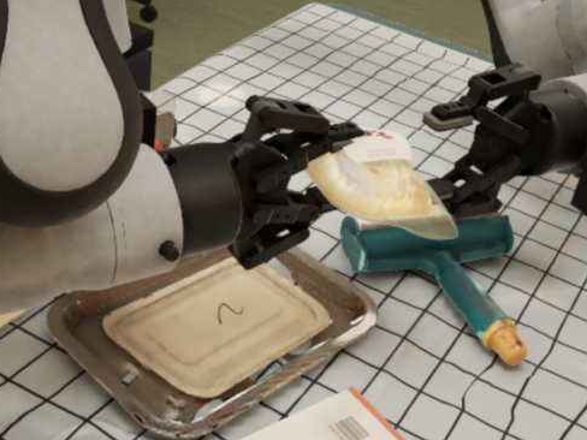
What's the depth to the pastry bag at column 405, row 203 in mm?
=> ~651 millimetres
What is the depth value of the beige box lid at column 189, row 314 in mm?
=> ~772 millimetres
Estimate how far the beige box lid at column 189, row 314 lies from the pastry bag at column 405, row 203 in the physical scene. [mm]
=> ~227 millimetres
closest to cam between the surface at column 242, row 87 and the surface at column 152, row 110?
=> the surface at column 152, row 110
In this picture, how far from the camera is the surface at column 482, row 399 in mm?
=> ~749 millimetres
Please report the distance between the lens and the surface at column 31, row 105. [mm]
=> ~421 millimetres
